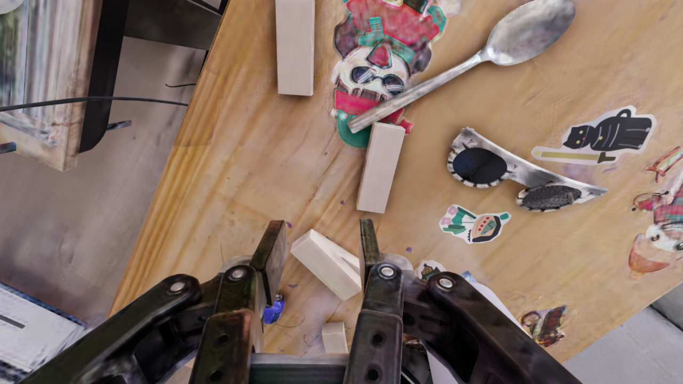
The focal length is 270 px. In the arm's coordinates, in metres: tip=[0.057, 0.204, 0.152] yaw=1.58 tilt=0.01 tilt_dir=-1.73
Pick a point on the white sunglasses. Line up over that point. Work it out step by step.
White sunglasses: at (470, 166)
Spot straight below the gripper: (331, 168)
Offset right in the image ≈ 0.116 m
Offset up in the image ≈ 0.006 m
Image right, in the arm's axes = (cos(yaw), sin(yaw)) = (cos(1.58), sin(1.58)) = (-0.009, 1.000)
Image up, in the arm's axes = (-sin(yaw), cos(yaw)) = (-1.000, -0.009)
Move = offset right × image right + offset up × image up = 0.116 × (-0.009, 1.000) + 0.006 × (-1.000, -0.009) = (-0.007, 0.116) m
New position = tip + move = (0.057, 0.204) + (-0.007, 0.116) = (0.050, 0.320) m
Distance to move = √((-0.007)² + 0.116²) = 0.116 m
Lined up to begin with (within 0.02 m)? 0.116 ≥ 0.02, so no
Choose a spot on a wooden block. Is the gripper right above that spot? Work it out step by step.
Wooden block: at (288, 46)
Spot straight below the gripper: (331, 168)
Offset right in the image ≈ -0.027 m
Offset up in the image ≈ 0.094 m
Image right, in the arm's axes = (cos(yaw), sin(yaw)) = (cos(1.58), sin(1.58)) = (-0.009, 1.000)
Image up, in the arm's axes = (-sin(yaw), cos(yaw)) = (-1.000, -0.009)
Move = offset right × image right + offset up × image up = -0.027 × (-0.009, 1.000) + 0.094 × (-1.000, -0.009) = (-0.094, -0.028) m
New position = tip + move = (0.057, 0.204) + (-0.094, -0.028) = (-0.037, 0.176) m
Distance to move = √((-0.094)² + (-0.028)²) = 0.098 m
Lined up (within 0.02 m)? 0.098 ≥ 0.02, so no
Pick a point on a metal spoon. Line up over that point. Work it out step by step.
Metal spoon: at (537, 18)
Spot straight below the gripper: (331, 168)
Offset right in the image ≈ 0.143 m
Offset up in the image ≈ 0.111 m
Image right, in the arm's axes = (cos(yaw), sin(yaw)) = (cos(1.58), sin(1.58)) = (-0.009, 1.000)
Image up, in the arm's axes = (-sin(yaw), cos(yaw)) = (-1.000, -0.009)
Move = offset right × image right + offset up × image up = 0.143 × (-0.009, 1.000) + 0.111 × (-1.000, -0.009) = (-0.112, 0.142) m
New position = tip + move = (0.057, 0.204) + (-0.112, 0.142) = (-0.055, 0.346) m
Distance to move = √((-0.112)² + 0.142²) = 0.181 m
Lined up to begin with (within 0.02 m)? 0.181 ≥ 0.02, so no
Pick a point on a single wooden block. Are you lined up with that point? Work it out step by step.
Single wooden block: at (333, 344)
Spot straight below the gripper: (331, 168)
Offset right in the image ≈ -0.001 m
Offset up in the image ≈ -0.204 m
Image right, in the arm's axes = (cos(yaw), sin(yaw)) = (cos(1.58), sin(1.58)) = (-0.009, 1.000)
Image up, in the arm's axes = (-sin(yaw), cos(yaw)) = (-1.000, -0.009)
Move = offset right × image right + offset up × image up = -0.001 × (-0.009, 1.000) + (-0.204) × (-1.000, -0.009) = (0.204, 0.001) m
New position = tip + move = (0.057, 0.204) + (0.204, 0.001) = (0.261, 0.205) m
Distance to move = √(0.204² + 0.001²) = 0.204 m
Lined up (within 0.02 m)? 0.204 ≥ 0.02, so no
